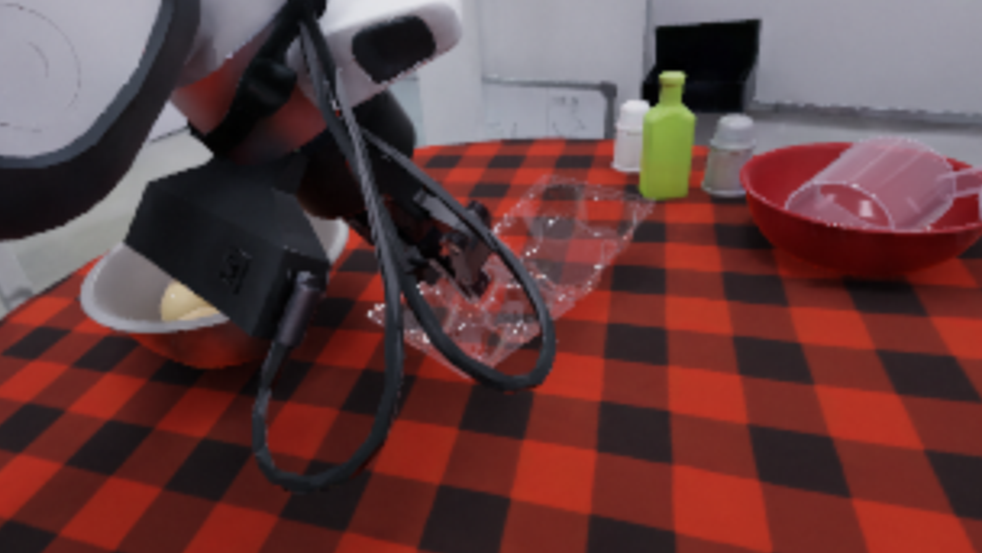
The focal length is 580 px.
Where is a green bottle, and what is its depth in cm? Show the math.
Pixel: (654, 182)
Edges: (662, 200), (673, 71)
Apparent size = sqrt((673 - 662)^2 + (200 - 71)^2) = 129 px
True size: about 12.2 cm
Distance = focal length * true size / apparent size = 580 * 12.2 / 129 = 54.9 cm
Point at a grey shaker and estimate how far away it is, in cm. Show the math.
Pixel: (718, 179)
Edges: (721, 196), (738, 117)
Apparent size = sqrt((738 - 721)^2 + (196 - 117)^2) = 81 px
True size: about 7.6 cm
Distance = focal length * true size / apparent size = 580 * 7.6 / 81 = 54.4 cm
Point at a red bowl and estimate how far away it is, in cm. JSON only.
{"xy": [789, 169], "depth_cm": 51.1}
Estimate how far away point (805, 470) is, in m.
0.302
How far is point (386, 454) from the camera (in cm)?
34.7
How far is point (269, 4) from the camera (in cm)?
21.0
